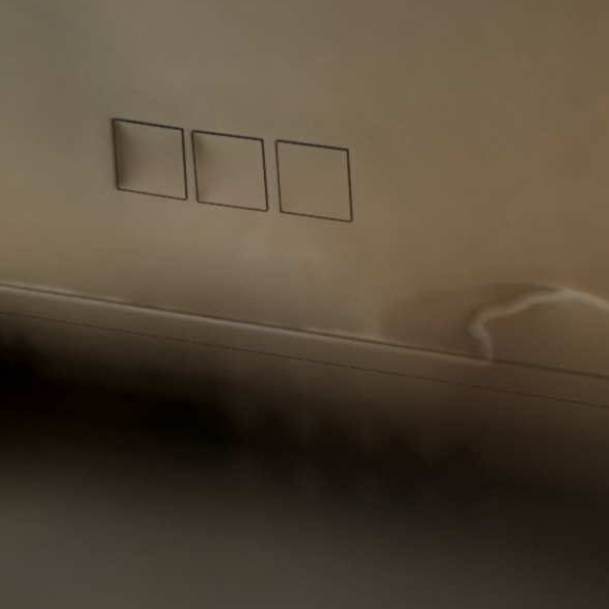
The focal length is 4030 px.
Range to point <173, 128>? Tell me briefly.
About 4.49 m.
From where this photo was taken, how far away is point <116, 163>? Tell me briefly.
4.55 m from the camera.
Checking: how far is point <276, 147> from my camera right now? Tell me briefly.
4.45 m.
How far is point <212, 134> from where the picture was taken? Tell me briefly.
I'd say 4.47 m.
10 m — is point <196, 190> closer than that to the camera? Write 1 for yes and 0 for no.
1
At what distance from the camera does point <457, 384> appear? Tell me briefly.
It's 4.48 m away.
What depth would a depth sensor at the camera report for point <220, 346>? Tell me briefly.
Roughly 4.60 m from the viewpoint.
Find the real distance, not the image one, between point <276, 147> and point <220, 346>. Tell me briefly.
0.28 m or so.
